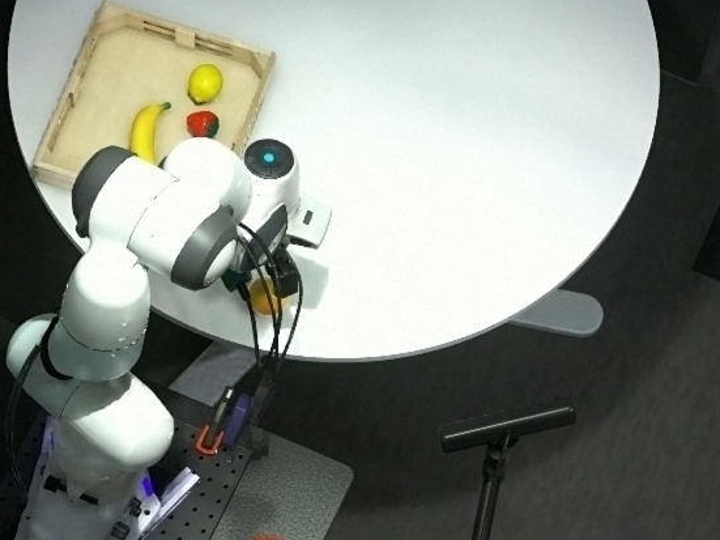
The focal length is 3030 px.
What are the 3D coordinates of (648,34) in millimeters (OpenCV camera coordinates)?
(449, -366, 4717)

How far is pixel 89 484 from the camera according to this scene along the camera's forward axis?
4.124 m

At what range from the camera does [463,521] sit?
5.158 m

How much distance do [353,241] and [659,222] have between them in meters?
1.036

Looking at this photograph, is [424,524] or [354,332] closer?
[354,332]

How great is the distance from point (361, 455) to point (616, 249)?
60.8 cm

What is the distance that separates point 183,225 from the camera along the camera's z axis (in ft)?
12.141

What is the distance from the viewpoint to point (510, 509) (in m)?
5.171

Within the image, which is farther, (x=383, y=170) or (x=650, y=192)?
(x=650, y=192)

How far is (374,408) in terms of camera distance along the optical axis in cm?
523.9

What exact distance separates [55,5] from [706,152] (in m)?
1.370

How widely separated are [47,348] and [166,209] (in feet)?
0.992

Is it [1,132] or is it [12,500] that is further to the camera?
[1,132]

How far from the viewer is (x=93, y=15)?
4687 millimetres

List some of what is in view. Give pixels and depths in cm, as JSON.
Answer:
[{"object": "yellow lemon", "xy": [211, 80], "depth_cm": 458.5}, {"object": "red strawberry", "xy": [205, 126], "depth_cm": 456.2}, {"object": "yellow banana", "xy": [141, 128], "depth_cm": 455.7}]

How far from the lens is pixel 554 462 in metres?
5.213

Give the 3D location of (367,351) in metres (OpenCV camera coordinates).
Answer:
(0.012, 0.119, 4.465)

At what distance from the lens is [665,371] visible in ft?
17.376
